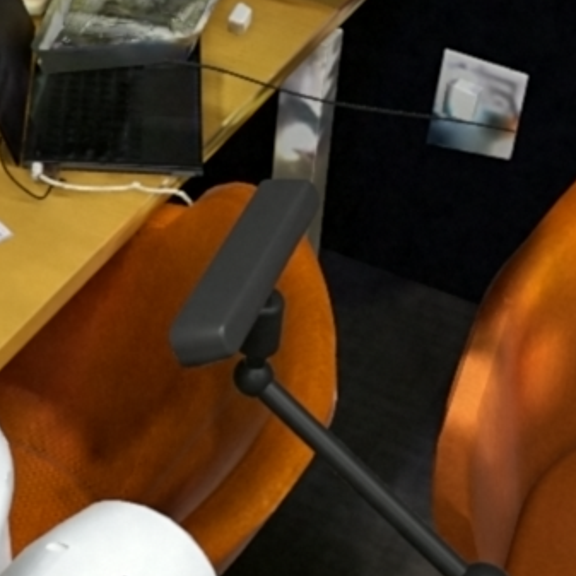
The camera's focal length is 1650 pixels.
distance camera the black laptop near (x=123, y=108)
Answer in metres. No need to be exact. Number only.
1.9
Looking at this photo, what's the depth of the spot at (x=528, y=67) in metres? No need to be exact. Number only.
2.6
What is the distance between the spot at (x=472, y=53) and the black laptop near (x=123, y=108), measured point to point in metres? No need to be exact. Number only.
0.9
Does the spot at (x=101, y=47) appear deeper in the image than the spot at (x=264, y=493)? Reply YES or NO.
YES
How far away does the spot at (x=137, y=113) sit from the point where this was shot in metres? No need to be exact. Number only.
1.9
